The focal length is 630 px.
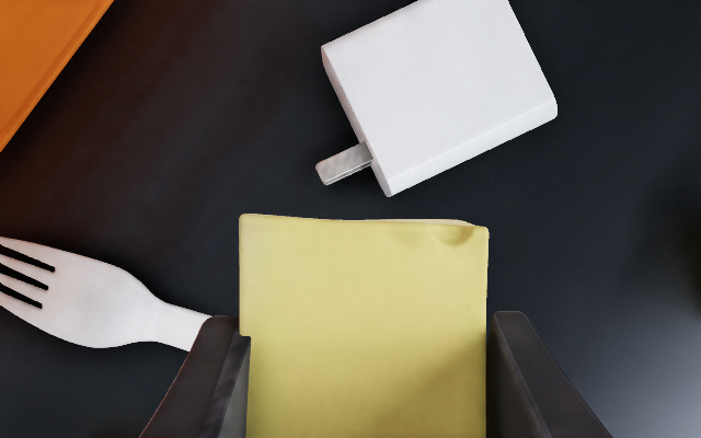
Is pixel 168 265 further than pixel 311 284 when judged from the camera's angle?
Yes

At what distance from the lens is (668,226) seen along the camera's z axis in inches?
7.71

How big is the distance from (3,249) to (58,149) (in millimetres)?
35

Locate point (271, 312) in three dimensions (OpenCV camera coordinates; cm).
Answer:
(-1.1, 1.3, 8.5)

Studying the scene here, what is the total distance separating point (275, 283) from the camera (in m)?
0.085

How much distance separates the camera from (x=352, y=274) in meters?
0.085

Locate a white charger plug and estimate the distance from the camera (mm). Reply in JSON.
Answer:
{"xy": [428, 116], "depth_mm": 167}

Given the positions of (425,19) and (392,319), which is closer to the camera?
(392,319)

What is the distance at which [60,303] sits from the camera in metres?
0.183

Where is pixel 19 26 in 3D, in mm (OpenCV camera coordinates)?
(-85, -49, 162)

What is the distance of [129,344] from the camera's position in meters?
0.194

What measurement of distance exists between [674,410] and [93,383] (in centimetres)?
17.8

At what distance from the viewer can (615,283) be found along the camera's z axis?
0.195m

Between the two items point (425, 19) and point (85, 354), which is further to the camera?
point (85, 354)

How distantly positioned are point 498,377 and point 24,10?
0.484 ft

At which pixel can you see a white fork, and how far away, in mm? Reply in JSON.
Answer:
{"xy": [94, 297], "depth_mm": 182}

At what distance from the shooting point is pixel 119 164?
195mm

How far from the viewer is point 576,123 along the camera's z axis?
0.644ft

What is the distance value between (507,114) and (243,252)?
0.104m
